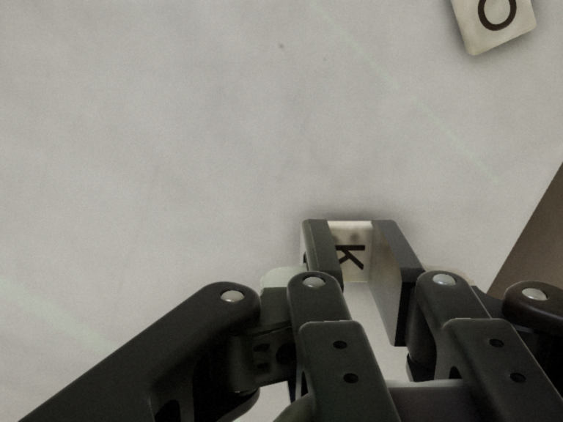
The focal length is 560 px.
**Looking at this photo, is the surface at <49, 12> farther from the camera than the surface at <328, 413>? True or false?**
True

**Determine the distance from the surface at <188, 182> to the surface at <328, 413>. In cm, please. Reply in plain English.**
A string stretched from the surface at <188, 182> to the surface at <328, 413> would measure 10.6 cm.

**The surface at <188, 182> is how far from the camera, in cm? Reply in plain English.**
The estimated depth of the surface at <188, 182> from the camera is 17.3 cm.

**nearer the camera? the surface at <288, 8> or the surface at <418, 391>
Reply in plain English.**
Between the surface at <288, 8> and the surface at <418, 391>, the one closer to the camera is the surface at <418, 391>.

**Need to know the nearer one: the surface at <547, 247> or the surface at <324, 171>. Reply in plain English.**
Looking at the surface at <547, 247> and the surface at <324, 171>, the camera sits closer to the surface at <324, 171>.

